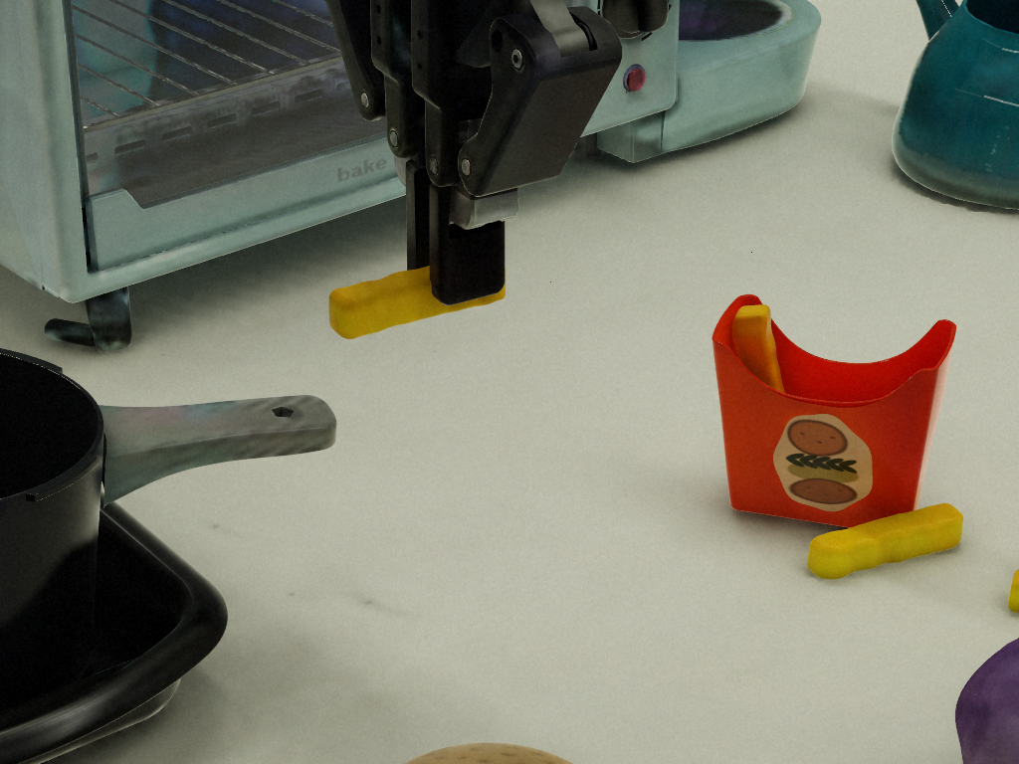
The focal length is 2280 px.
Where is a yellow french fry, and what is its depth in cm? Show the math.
Position in the image: (893, 530)
Opposite edges: (807, 562), (963, 521)
Apparent size = √((963 − 807)² + (562 − 521)²) = 161 px
Physical size ≈ 5.5 cm
Depth = focal length × physical size ÷ apparent size = 2280 × 5.5 ÷ 161 = 77.9 cm
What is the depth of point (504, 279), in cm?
65.8
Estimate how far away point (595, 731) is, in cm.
66.5
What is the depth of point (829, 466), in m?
0.75
